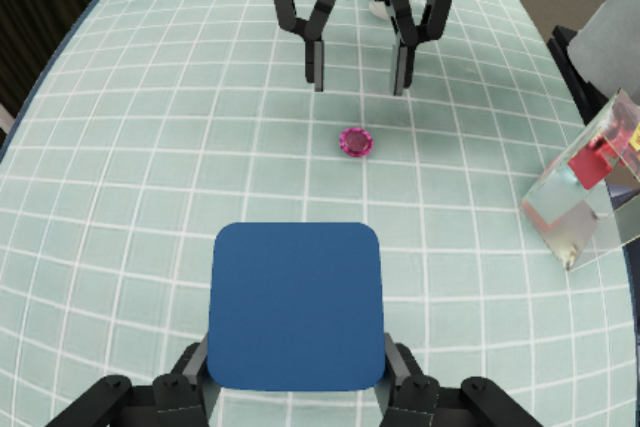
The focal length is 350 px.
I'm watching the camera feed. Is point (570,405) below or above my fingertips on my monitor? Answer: Below
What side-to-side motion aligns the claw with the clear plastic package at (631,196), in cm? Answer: Right: 22 centimeters
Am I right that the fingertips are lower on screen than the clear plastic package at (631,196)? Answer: Yes
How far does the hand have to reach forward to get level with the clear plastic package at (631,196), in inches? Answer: 1 inch
